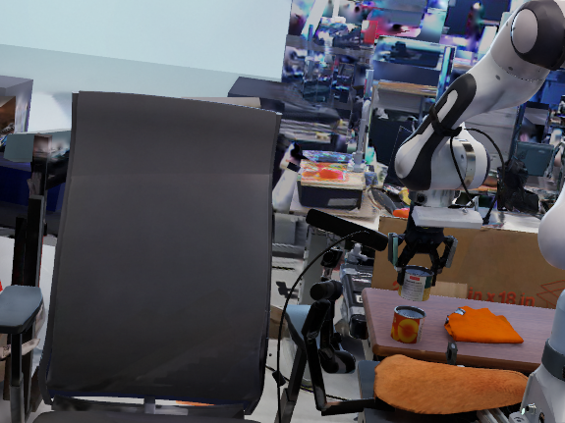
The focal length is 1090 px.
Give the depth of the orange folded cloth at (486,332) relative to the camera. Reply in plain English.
From the lens, the orange folded cloth at (486,332) is about 2.27 metres away.
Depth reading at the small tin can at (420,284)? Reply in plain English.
Relative to the camera, the small tin can at (420,284) sits at a depth of 2.17 metres.
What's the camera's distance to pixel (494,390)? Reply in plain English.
Pixel (494,390) has a depth from the camera of 1.83 metres.
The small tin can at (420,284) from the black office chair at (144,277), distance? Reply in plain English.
A straight line from the small tin can at (420,284) to the black office chair at (144,277) would be 0.59 metres long.
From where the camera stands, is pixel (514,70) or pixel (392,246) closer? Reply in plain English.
Pixel (514,70) and pixel (392,246) differ in depth, and the closer of them is pixel (514,70).
